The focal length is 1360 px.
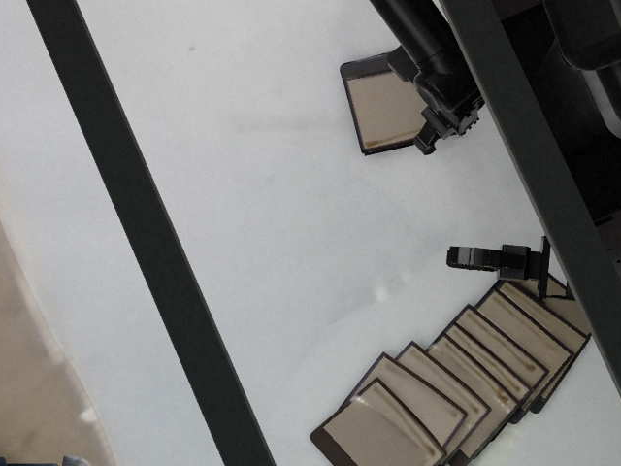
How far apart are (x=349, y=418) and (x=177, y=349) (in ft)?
3.792

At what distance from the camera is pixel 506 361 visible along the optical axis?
234.7 centimetres

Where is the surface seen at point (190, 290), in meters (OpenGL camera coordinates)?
(-0.108, -0.052, -1.234)

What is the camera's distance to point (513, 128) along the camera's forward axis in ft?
4.025

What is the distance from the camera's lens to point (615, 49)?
1827 millimetres

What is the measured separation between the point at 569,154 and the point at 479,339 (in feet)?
2.240

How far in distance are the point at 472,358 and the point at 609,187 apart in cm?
70.4

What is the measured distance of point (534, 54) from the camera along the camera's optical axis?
2900mm

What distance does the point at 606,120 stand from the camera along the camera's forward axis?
6.873 ft

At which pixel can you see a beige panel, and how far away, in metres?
[423, 396], 2.341 metres

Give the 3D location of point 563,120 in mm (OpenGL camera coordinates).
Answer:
(497, 220, -2676)

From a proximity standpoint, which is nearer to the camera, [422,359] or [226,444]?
[226,444]

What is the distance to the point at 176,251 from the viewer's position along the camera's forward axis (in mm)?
1237

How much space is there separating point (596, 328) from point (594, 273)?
0.049 m

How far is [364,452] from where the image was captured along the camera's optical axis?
2.349m

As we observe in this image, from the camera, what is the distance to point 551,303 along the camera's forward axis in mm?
2358

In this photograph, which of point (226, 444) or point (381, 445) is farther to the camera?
point (381, 445)

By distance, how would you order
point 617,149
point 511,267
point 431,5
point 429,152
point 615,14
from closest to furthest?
point 615,14
point 431,5
point 511,267
point 429,152
point 617,149
